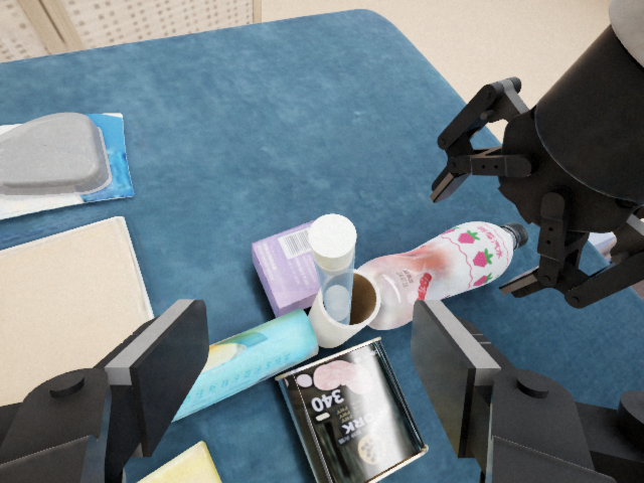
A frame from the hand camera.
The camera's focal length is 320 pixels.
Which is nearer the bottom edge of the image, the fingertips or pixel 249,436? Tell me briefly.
Pixel 249,436 is nearer the bottom of the image than the fingertips.
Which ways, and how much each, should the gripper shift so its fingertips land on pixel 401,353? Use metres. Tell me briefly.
0.085 m to the right, 0.134 m down and 0.195 m forward.
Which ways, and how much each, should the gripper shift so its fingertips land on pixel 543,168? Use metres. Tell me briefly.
0.133 m to the right, 0.049 m up and 0.098 m forward.
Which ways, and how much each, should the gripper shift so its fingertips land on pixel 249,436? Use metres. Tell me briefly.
0.058 m to the left, 0.173 m down and 0.133 m forward.
